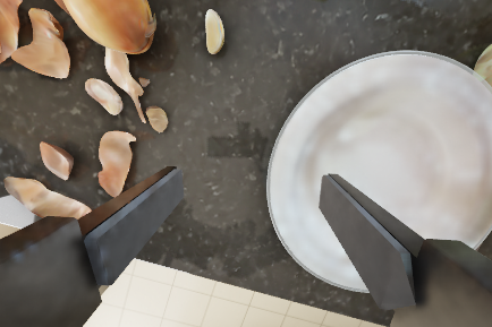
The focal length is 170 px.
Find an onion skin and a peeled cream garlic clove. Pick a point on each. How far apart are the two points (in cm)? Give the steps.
Onion skin: at (58, 62), depth ≈ 15.4 cm
Peeled cream garlic clove: at (217, 27), depth ≈ 14.4 cm
Offset in the image plane ≈ 14.8 cm
Depth offset = 15.4 - 14.4 = 1.0 cm
Distance = √(offset in the image plane² + depth offset²) = √(14.8² + 1.0²) = 14.8 cm
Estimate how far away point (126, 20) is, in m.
0.120
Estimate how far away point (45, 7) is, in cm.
15.3
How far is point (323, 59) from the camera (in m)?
0.165
